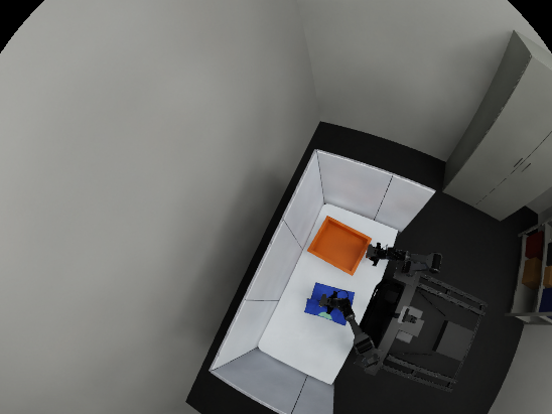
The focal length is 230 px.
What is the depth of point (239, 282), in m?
2.395
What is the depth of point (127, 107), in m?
0.702
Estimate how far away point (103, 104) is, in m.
0.598
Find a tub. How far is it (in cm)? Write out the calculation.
Location: (335, 250)
Endpoints: (317, 232), (362, 257)
Span in pixels = √((362 − 317)² + (257 − 232)²) = 51 px
Real span ≈ 35.1 cm
Depth = focal length × real span / span in pixels = 230 × 35.1 / 51 = 158.3 cm
